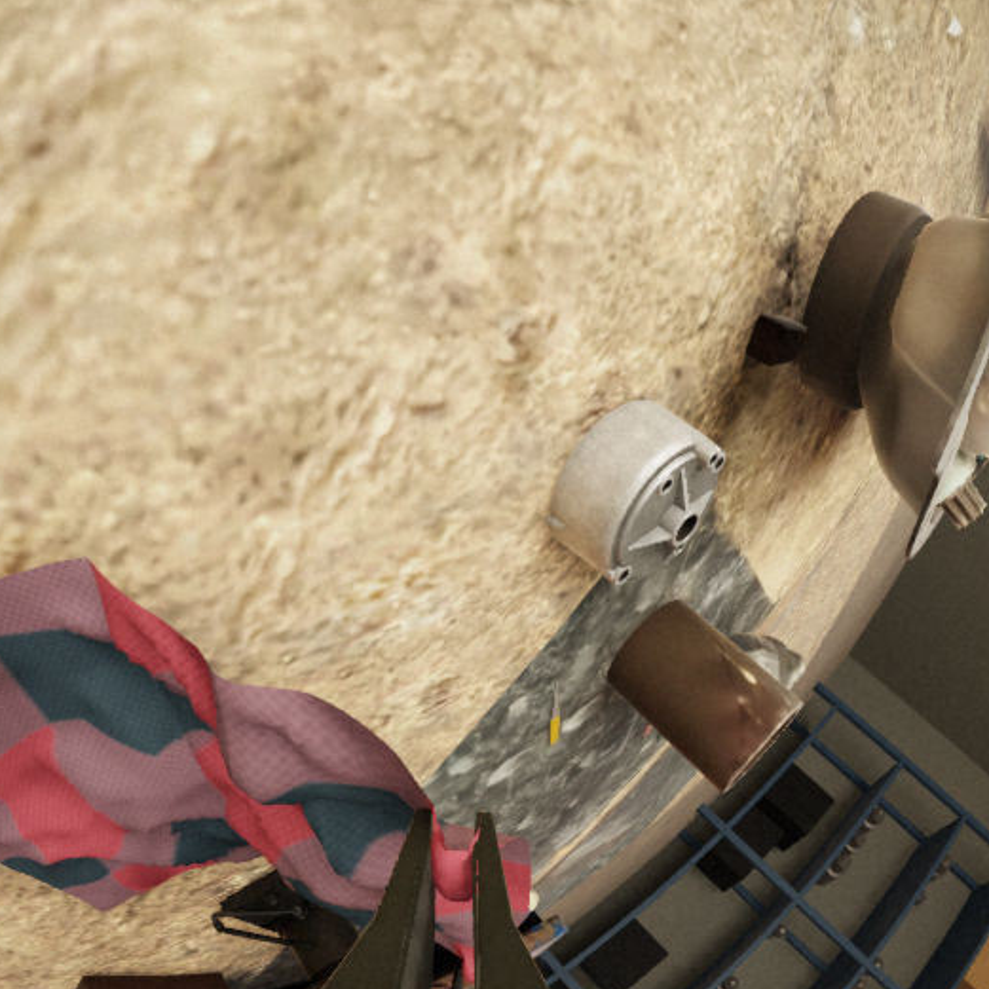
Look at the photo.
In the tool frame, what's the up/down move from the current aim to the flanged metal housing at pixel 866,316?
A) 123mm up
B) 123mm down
A
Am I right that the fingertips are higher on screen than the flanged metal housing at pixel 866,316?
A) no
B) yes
A
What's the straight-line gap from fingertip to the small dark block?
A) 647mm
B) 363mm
B
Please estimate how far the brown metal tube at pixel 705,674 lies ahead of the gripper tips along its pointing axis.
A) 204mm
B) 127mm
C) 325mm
C
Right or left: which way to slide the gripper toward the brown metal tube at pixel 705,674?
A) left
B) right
B
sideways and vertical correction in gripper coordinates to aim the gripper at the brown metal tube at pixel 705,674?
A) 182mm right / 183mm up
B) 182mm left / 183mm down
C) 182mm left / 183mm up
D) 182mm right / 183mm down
D
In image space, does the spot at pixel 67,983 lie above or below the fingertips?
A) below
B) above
A
